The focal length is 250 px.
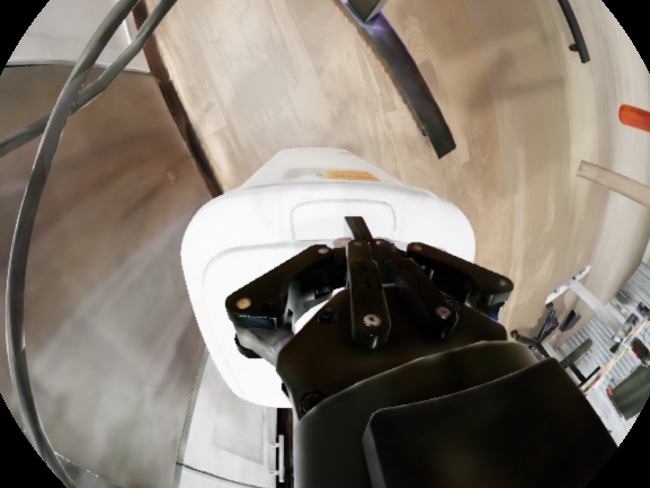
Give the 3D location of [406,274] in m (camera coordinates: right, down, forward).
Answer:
(0.032, 0.012, 0.096)

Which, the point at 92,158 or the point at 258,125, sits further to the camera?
the point at 258,125

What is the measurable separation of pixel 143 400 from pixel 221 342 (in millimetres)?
173

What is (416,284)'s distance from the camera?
0.293 feet

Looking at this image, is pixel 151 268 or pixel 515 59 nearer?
pixel 151 268

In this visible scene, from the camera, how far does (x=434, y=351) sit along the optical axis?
0.07m

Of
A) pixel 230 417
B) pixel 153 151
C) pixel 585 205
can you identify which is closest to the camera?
pixel 230 417

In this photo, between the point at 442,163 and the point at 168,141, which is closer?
the point at 168,141

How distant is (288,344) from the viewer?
0.242 feet

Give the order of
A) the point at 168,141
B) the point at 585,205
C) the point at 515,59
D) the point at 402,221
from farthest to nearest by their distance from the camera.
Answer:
the point at 585,205 > the point at 515,59 > the point at 168,141 > the point at 402,221

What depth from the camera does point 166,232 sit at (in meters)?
0.42

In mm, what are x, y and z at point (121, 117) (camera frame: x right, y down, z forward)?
(-408, -246, 333)

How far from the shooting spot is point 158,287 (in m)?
0.36

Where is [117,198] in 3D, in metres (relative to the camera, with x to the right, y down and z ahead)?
(-0.347, -0.071, 0.311)

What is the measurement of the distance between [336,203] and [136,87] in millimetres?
590

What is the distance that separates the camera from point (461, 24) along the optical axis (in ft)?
1.68

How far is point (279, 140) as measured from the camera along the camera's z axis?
690mm

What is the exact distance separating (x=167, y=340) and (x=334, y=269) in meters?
0.37

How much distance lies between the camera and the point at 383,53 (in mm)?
505

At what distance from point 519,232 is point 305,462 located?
129.9cm

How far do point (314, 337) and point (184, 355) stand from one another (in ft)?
1.33

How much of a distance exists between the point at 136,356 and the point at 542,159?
1434 mm

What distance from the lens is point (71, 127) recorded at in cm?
21.1
